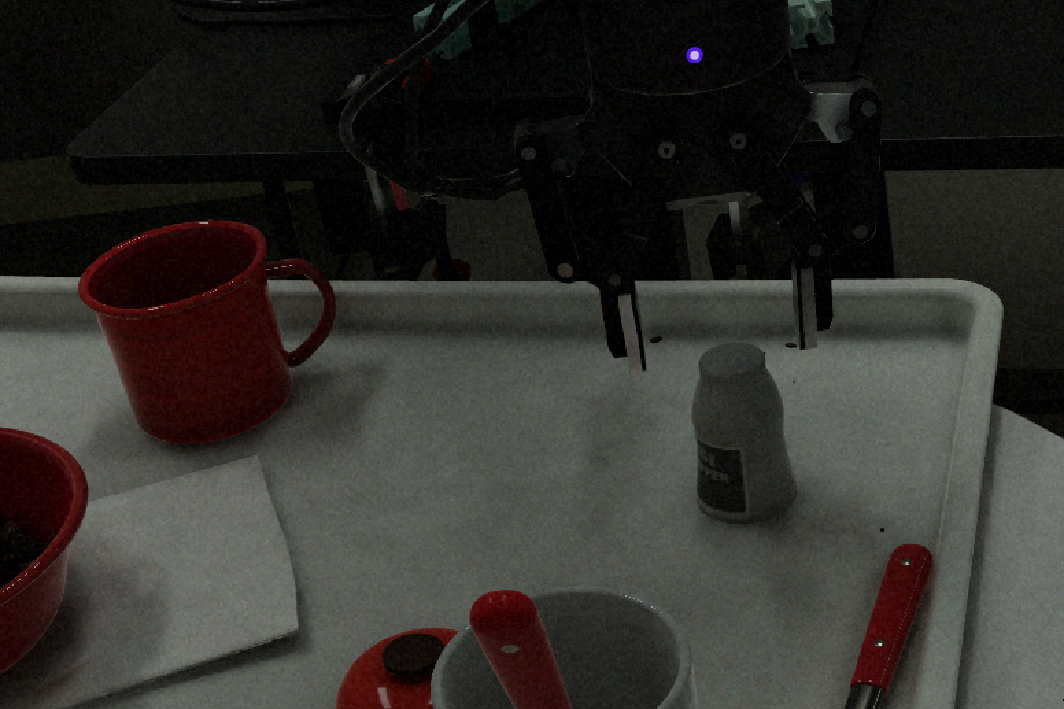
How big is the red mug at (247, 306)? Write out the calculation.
Physical span ≈ 10.9 cm
Edge pixels: (116, 367), (322, 273)
Apparent span = √((322 − 116)² + (367 − 273)²) = 226 px
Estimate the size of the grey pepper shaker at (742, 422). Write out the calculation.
Physical span ≈ 7.8 cm
Edge pixels: (738, 341), (748, 523)
Apparent span = √((748 − 738)² + (523 − 341)²) = 182 px
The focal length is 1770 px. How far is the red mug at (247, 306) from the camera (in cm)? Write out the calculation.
Distance = focal length × physical span ÷ apparent span = 1770 × 10.9 ÷ 226 = 85.4 cm
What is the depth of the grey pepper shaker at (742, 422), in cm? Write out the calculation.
Distance = focal length × physical span ÷ apparent span = 1770 × 7.8 ÷ 182 = 75.9 cm
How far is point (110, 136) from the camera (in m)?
1.053
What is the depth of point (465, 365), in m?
0.896
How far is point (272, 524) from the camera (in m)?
0.790
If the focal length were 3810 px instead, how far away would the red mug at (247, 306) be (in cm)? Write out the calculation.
Distance = focal length × physical span ÷ apparent span = 3810 × 10.9 ÷ 226 = 183.8 cm
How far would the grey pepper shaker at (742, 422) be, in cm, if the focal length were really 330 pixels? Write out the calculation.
Distance = focal length × physical span ÷ apparent span = 330 × 7.8 ÷ 182 = 14.1 cm
